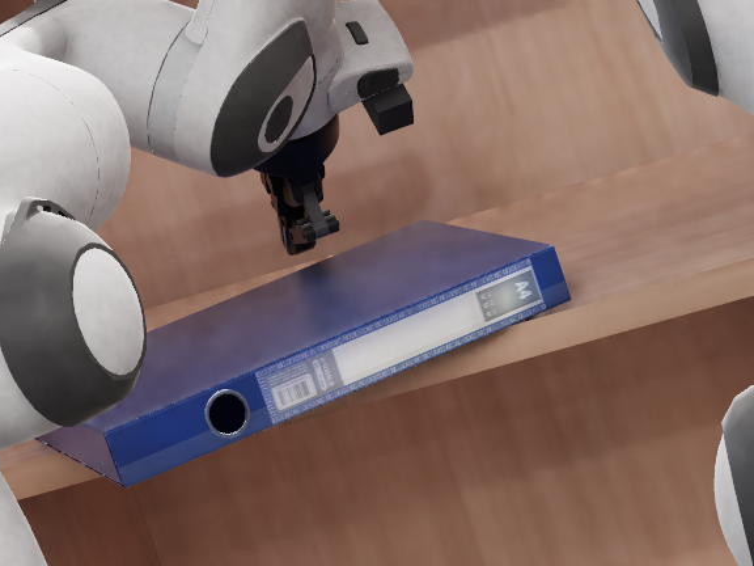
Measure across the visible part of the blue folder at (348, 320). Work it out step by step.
Physical size ≈ 34.7 cm
Edge pixels: (49, 447), (536, 241)
Size in pixels = √((536 - 49)² + (447 - 241)²) = 529 px
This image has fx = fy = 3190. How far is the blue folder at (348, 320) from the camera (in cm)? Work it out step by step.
Depth = focal length × physical size / size in pixels = 3190 × 34.7 / 529 = 209.2 cm
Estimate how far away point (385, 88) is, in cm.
213.0
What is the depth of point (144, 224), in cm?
249.1
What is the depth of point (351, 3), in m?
2.148
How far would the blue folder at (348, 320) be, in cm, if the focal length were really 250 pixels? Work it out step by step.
Depth = focal length × physical size / size in pixels = 250 × 34.7 / 529 = 16.4 cm
